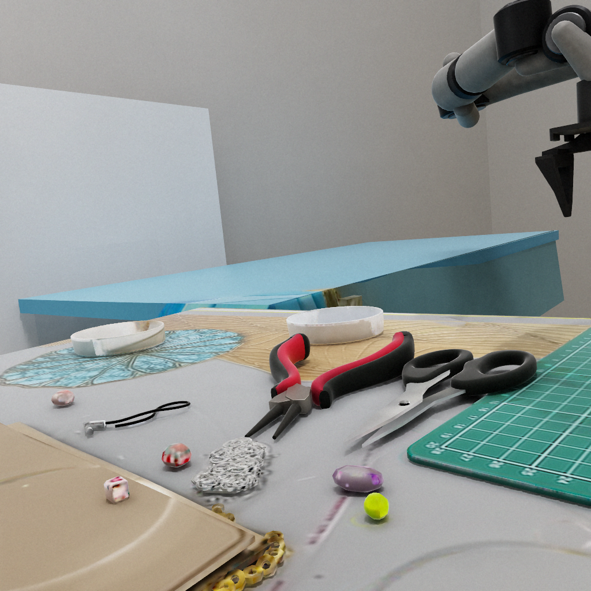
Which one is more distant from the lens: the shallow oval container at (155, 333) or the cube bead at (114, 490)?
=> the shallow oval container
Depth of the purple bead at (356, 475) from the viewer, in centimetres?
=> 16.9 centimeters
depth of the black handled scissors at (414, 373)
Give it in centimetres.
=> 26.2 centimeters
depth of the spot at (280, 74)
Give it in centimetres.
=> 160.9 centimeters
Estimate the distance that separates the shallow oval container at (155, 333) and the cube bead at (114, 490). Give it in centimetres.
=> 27.0 centimeters
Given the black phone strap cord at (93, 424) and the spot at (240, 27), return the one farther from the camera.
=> the spot at (240, 27)
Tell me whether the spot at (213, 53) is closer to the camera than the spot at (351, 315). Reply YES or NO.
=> NO
